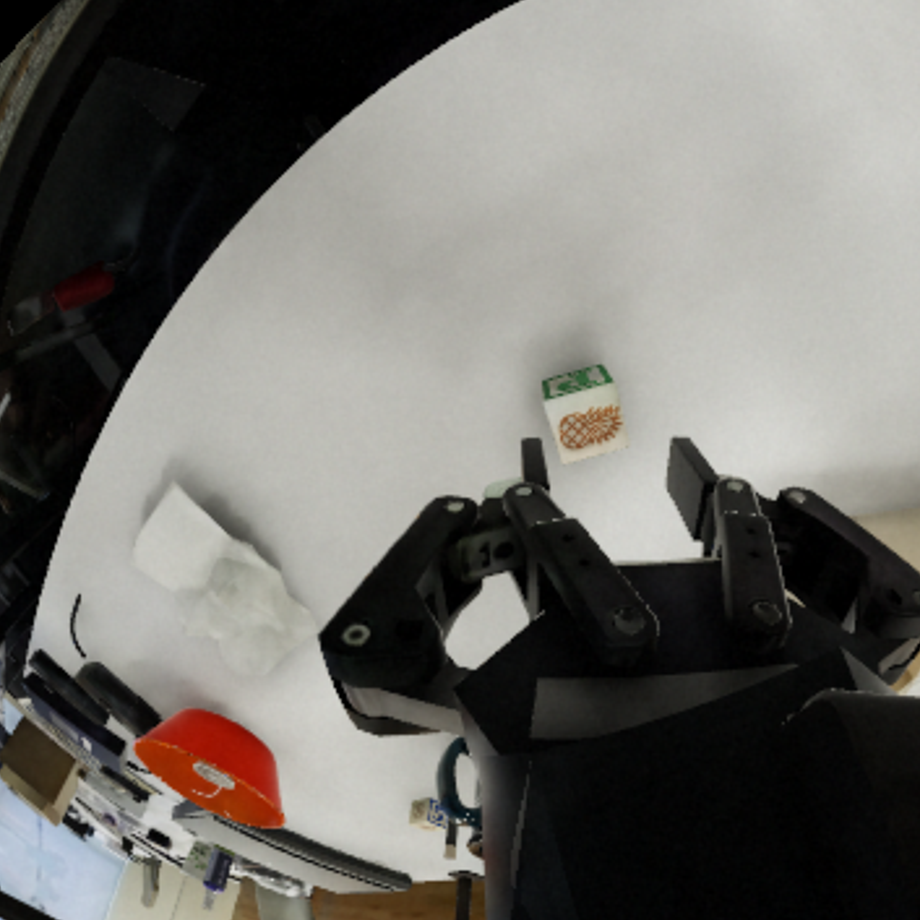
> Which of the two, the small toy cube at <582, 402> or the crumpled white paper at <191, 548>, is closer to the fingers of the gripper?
The small toy cube
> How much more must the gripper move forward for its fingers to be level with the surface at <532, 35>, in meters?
Approx. 0.048 metres
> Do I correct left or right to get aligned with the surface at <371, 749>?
Left
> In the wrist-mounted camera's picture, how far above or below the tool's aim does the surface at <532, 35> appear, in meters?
0.174 metres up
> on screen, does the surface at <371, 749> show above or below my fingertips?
Below
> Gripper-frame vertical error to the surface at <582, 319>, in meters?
0.044 metres up
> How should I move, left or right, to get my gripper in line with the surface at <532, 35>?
Left
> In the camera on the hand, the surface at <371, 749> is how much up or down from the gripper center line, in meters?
0.310 metres down
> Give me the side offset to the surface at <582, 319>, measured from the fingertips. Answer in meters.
0.004 metres to the left
